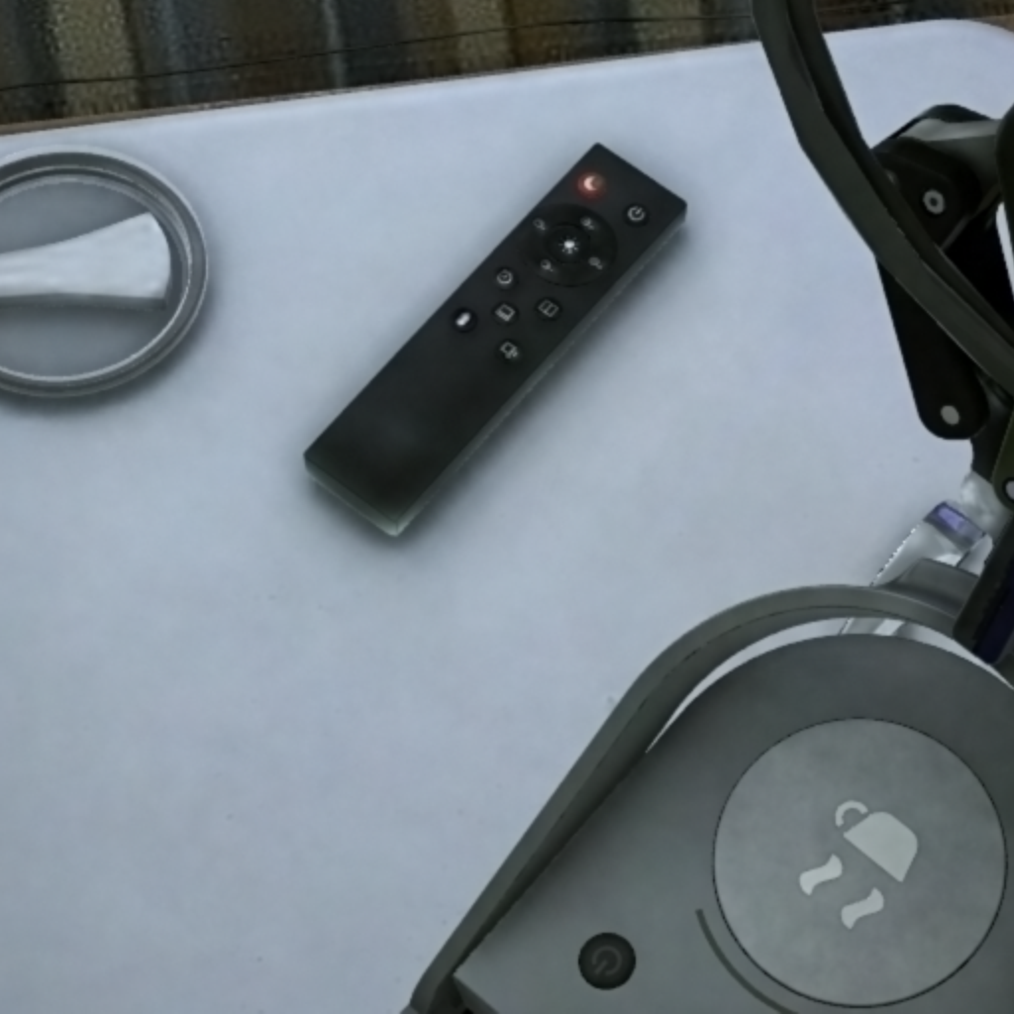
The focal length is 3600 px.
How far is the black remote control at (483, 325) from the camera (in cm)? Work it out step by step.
Physical size ≈ 4.0 cm
Endpoints: (451, 295), (540, 378)
Size in pixels = √((540 - 451)² + (378 - 295)²) = 122 px
Distance = focal length · physical size / size in pixels = 3600 · 4.0 / 122 = 118.0 cm
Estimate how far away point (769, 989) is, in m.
0.737
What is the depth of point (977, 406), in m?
0.678
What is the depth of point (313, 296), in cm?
117.3
